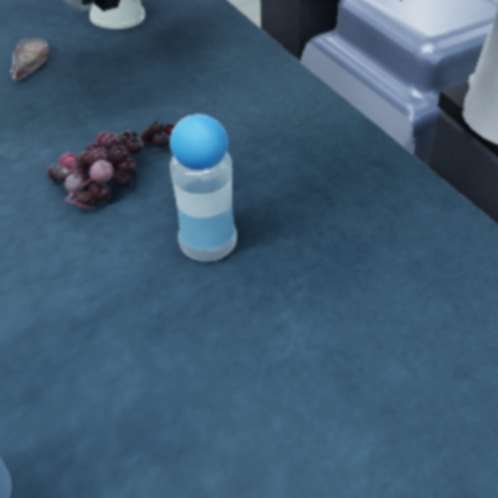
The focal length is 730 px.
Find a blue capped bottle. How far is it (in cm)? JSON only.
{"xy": [208, 212], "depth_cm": 67.7}
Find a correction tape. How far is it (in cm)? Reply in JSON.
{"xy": [31, 48], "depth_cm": 96.6}
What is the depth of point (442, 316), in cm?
68.4
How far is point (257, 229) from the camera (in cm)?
75.7
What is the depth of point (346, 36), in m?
1.135
